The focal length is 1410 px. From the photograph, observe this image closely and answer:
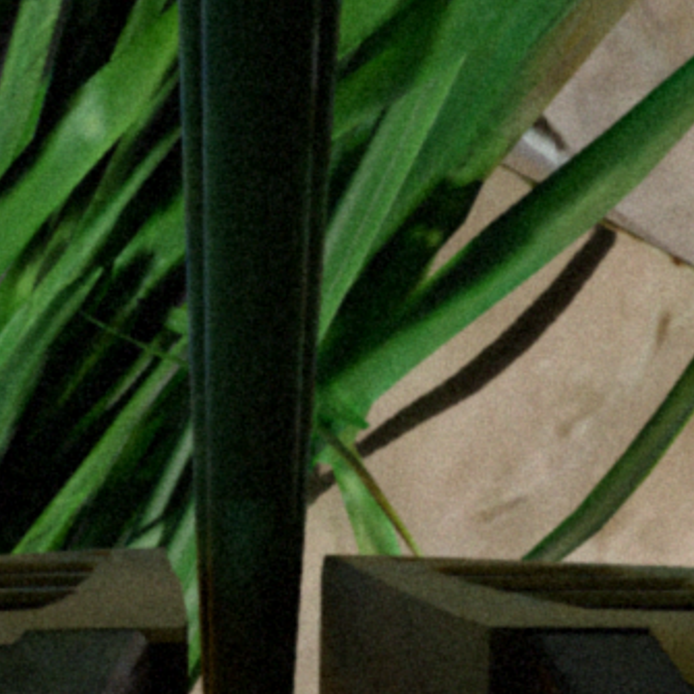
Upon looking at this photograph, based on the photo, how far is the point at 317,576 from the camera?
0.31m

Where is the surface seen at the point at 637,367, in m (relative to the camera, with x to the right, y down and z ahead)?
(0.062, 0.004, 0.314)

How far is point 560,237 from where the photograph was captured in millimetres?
250

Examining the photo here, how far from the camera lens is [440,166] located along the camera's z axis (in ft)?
0.84

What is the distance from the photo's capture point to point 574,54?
273mm

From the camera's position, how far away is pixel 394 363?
0.798ft

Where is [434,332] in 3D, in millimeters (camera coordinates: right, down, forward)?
(15, -3, 245)

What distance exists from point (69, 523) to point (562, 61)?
12.7cm

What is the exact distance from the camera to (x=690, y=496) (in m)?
0.33

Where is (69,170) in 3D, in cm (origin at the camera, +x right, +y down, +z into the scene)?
(-3.9, -2.5, 19.5)

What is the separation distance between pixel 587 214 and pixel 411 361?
0.133ft

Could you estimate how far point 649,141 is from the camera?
25.0 centimetres

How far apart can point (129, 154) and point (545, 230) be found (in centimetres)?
7.3

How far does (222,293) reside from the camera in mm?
91

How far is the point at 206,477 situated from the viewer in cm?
9.7

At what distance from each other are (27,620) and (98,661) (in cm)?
1.1
